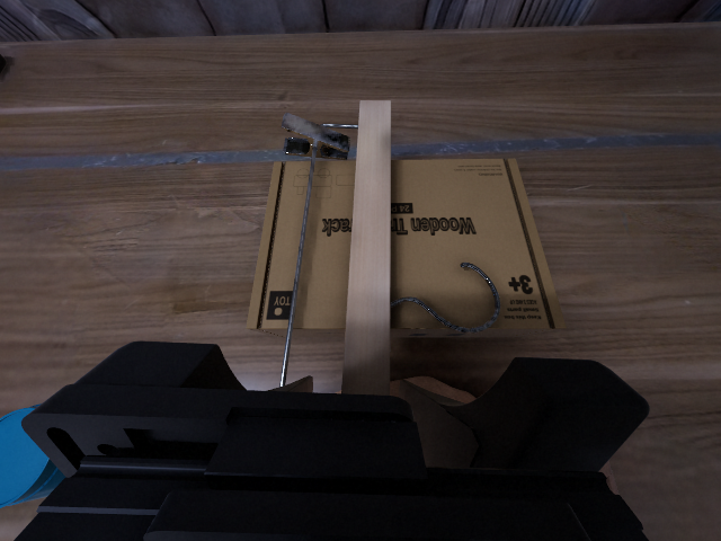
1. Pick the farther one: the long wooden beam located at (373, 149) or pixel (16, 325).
pixel (16, 325)
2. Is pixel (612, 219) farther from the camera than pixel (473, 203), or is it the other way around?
pixel (612, 219)
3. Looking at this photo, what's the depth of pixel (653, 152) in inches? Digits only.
11.3
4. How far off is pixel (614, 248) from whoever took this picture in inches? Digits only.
9.6
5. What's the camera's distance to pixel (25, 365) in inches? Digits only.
8.4
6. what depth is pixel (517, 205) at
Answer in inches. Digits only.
7.5
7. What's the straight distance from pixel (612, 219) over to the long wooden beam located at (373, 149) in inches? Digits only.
10.6
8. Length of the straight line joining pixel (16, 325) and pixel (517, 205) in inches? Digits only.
18.2
